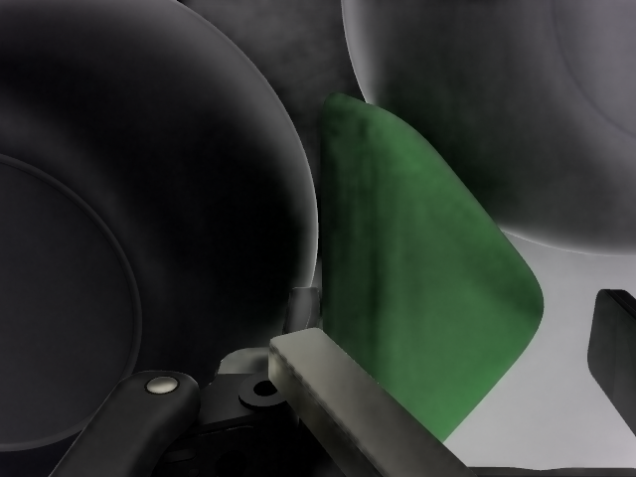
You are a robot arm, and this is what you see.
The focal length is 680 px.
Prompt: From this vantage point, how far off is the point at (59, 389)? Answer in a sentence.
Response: That's 18.1 centimeters.

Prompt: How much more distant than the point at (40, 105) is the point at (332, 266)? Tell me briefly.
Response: About 3.9 centimeters.

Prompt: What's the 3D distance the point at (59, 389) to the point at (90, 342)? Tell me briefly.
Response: Roughly 1.7 centimeters in a straight line.

